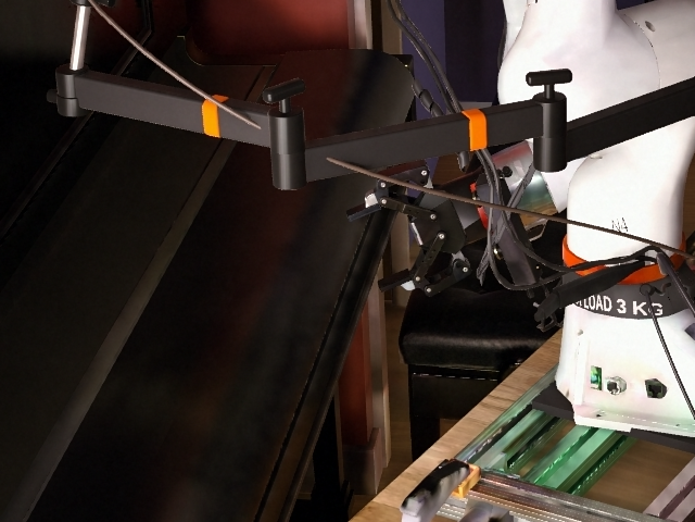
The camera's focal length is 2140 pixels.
Relative to the camera, point x=174, y=252 sits at a depth of 7.8 ft.
From the look of it, point x=331, y=107 is 9.0 ft from the camera.
When point x=442, y=148 and point x=561, y=372 are compared by camera distance, the farther is point x=561, y=372.
In this photo, of point x=560, y=373 and point x=412, y=99, the more distant one is point x=412, y=99.
The distance between the lens and point x=437, y=449 is 7.0 ft.
